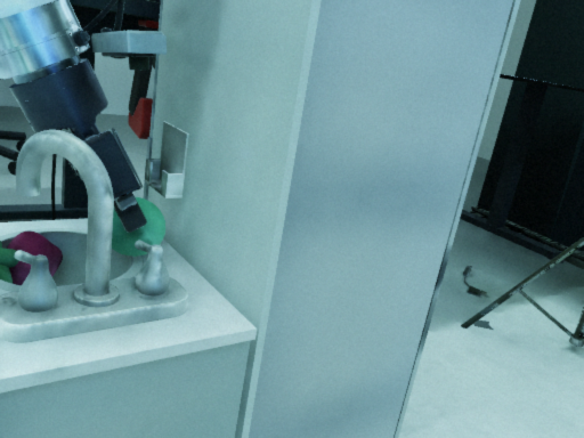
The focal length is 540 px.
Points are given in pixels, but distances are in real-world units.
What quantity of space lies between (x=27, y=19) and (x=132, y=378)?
12.09 inches

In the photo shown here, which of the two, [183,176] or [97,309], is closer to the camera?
[97,309]

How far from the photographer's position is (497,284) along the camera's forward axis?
1.93 metres

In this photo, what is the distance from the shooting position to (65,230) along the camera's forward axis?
624 millimetres

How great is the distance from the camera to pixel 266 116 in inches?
18.27

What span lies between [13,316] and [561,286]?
201.7cm

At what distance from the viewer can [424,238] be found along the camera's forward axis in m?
0.59

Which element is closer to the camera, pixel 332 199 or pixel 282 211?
pixel 282 211

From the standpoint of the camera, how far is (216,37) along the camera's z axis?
0.53 metres

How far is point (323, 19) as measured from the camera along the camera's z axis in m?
0.42

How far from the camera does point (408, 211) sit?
56.0cm

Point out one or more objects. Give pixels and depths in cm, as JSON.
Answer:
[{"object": "grey panel", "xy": [148, 140], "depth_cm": 67.7}, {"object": "toy tap knob", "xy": [34, 295], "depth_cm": 42.2}]

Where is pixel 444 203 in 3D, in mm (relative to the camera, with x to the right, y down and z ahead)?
(166, -17, 589)

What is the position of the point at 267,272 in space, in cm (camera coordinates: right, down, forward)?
(-2.2, 4.7, 47.8)

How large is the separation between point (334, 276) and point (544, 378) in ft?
3.57

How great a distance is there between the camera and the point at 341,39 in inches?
17.14

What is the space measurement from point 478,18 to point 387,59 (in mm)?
119

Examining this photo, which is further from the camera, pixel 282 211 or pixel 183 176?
pixel 183 176
